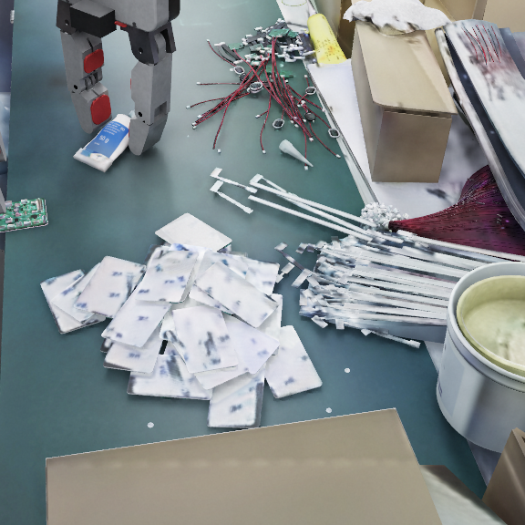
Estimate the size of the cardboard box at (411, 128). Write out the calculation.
True span ~ 17.7 cm
Endpoints: (394, 34), (421, 183)
Span in pixels = sqrt((421 - 394)**2 + (183 - 34)**2) = 151 px
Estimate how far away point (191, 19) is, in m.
1.181
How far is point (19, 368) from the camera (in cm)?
73.7
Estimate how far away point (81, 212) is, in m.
0.886
